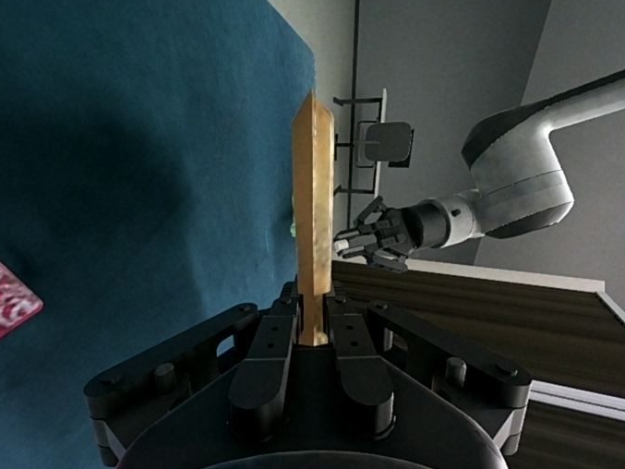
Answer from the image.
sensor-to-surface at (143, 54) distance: 15.9 centimetres
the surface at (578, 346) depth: 71.5 centimetres
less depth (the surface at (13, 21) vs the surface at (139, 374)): the surface at (139, 374)
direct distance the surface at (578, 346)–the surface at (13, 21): 122.5 centimetres
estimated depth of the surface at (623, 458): 49.8 centimetres
